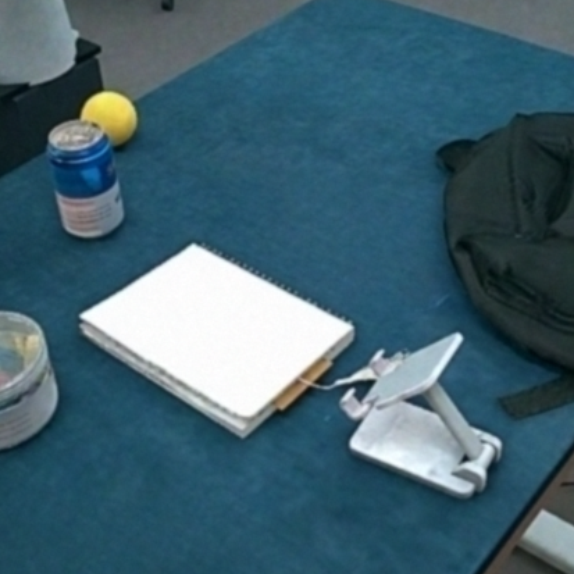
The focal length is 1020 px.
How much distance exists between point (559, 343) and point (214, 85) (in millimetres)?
626

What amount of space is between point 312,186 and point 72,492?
17.79 inches

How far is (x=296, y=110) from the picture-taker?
4.154 ft

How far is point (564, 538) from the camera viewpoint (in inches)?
63.01

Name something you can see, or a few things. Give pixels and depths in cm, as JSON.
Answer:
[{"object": "phone stand", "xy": [445, 432], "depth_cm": 85.1}, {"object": "open notebook", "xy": [216, 367], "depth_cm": 90.9}]

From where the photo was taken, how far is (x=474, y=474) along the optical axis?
80.3cm

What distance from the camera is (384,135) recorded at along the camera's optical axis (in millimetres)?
1213

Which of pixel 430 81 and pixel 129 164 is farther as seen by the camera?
pixel 430 81

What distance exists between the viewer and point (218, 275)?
39.70 inches

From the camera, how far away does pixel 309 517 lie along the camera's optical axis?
2.650ft

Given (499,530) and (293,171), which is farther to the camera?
(293,171)

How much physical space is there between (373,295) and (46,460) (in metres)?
0.34

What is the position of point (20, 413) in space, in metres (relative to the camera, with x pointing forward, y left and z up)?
(0.858, 0.217, -0.102)

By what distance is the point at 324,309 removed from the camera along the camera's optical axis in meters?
0.99

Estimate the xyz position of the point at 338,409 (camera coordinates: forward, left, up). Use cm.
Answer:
(88.9, -4.5, -10.4)

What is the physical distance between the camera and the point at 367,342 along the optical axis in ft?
3.11

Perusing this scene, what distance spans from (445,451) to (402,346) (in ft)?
0.44

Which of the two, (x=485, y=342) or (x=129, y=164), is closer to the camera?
(x=485, y=342)
